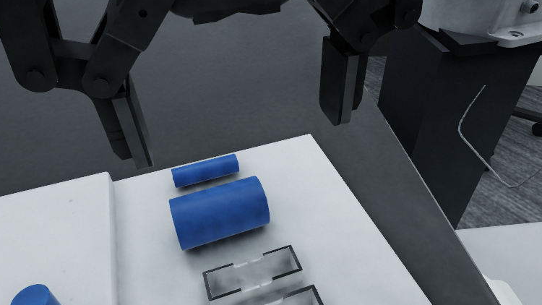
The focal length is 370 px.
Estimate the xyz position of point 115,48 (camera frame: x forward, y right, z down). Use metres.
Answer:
(0.121, -0.051, -0.034)

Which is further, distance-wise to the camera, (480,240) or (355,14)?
(480,240)

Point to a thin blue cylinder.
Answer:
[199,170]

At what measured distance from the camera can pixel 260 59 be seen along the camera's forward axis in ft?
1.472

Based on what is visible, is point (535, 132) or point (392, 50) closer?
point (392, 50)

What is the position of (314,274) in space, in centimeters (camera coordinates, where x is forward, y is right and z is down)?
(22.3, 2.6, 7.3)

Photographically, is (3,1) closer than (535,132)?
Yes

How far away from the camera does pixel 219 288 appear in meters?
0.216

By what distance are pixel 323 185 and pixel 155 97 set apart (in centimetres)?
21.3

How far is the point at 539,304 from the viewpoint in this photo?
74.1cm

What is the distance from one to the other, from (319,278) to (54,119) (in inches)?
11.88

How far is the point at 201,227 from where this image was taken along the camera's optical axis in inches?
8.69

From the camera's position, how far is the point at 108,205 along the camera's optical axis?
0.250 m

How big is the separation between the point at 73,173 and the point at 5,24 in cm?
22.1

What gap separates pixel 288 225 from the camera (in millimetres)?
251

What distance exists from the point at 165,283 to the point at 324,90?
14.6cm

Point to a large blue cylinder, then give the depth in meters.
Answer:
(204, 214), 0.221 meters

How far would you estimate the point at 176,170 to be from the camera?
0.894ft

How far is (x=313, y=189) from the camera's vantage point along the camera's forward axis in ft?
0.903
